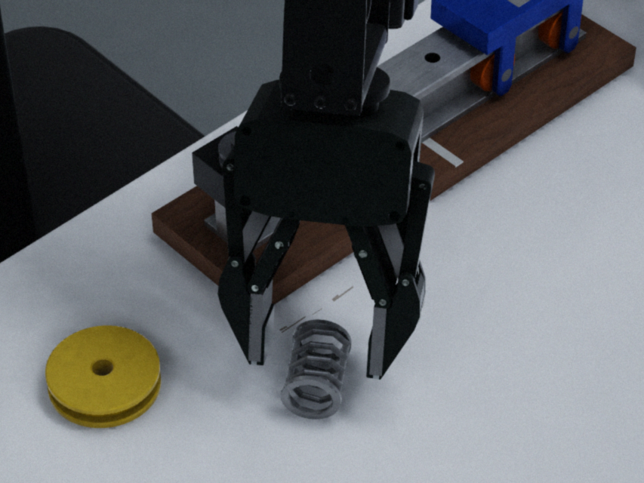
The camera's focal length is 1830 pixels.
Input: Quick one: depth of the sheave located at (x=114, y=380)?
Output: 89.3 centimetres or so.
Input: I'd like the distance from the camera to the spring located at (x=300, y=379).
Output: It's roughly 87.4 centimetres from the lens.
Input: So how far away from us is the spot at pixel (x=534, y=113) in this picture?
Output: I'd say 102.8 centimetres.
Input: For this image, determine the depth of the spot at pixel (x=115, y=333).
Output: I'd say 91.4 centimetres.
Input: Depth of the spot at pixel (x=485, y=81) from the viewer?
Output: The depth is 102.4 centimetres.
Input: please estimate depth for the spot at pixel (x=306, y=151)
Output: Maybe 81.5 centimetres.
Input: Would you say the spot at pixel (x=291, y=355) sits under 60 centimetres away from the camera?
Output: nope
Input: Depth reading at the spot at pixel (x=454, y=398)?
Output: 90.3 centimetres, roughly.
